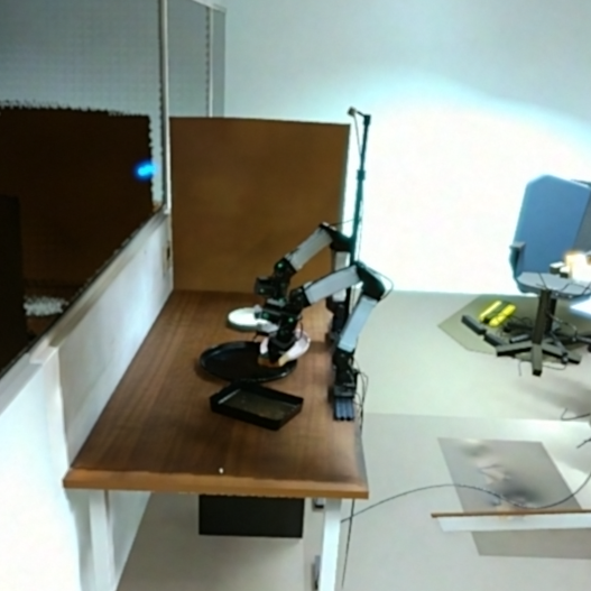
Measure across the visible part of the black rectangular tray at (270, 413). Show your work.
True size ≈ 27.8 cm
Edges: (215, 393), (295, 416)
Size in pixels = √((295 − 215)² + (416 − 393)²) = 83 px
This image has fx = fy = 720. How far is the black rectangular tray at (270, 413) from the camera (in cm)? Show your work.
Distance from the camera = focal length × true size ÷ size in pixels = 720 × 27.8 ÷ 83 = 241.2 cm
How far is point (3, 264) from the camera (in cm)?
155.8
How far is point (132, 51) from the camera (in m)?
2.587
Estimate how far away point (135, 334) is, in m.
2.691
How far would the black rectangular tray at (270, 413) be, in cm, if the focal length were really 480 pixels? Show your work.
Distance from the camera = focal length × true size ÷ size in pixels = 480 × 27.8 ÷ 83 = 160.8 cm
